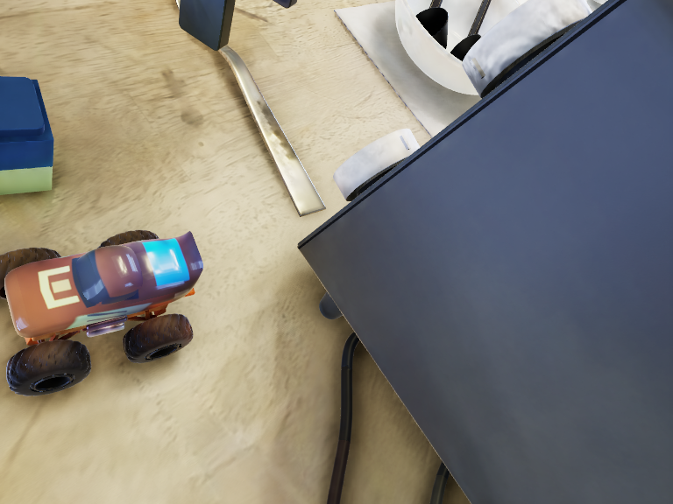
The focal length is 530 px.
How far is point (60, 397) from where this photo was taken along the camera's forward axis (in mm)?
208

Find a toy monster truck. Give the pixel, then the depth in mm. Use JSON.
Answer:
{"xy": [89, 304], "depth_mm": 189}

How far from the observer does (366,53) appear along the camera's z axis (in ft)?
1.321

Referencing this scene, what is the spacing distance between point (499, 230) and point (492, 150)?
2.7cm

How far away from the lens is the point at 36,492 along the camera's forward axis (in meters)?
0.191

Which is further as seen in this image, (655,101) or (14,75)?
(14,75)

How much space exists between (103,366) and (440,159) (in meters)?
0.160

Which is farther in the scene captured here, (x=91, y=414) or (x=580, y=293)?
(x=91, y=414)

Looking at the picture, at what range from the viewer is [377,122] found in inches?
14.72

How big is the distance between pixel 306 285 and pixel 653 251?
0.575 ft

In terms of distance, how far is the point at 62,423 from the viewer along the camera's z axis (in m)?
0.204

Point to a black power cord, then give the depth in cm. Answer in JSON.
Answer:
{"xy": [339, 478], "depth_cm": 23.6}

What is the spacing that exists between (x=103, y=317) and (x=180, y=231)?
7.9 centimetres

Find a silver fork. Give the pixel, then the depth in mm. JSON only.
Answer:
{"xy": [287, 160], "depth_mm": 313}

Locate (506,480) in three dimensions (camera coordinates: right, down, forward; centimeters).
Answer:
(7.0, 9.5, 21.7)

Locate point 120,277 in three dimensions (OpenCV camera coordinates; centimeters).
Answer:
(-7.8, 0.9, 18.9)

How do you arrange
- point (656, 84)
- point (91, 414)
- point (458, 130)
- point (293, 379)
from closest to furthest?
point (656, 84)
point (458, 130)
point (91, 414)
point (293, 379)

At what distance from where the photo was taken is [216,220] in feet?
0.911

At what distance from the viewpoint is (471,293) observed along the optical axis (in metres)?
0.193

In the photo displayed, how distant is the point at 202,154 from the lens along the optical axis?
0.963ft
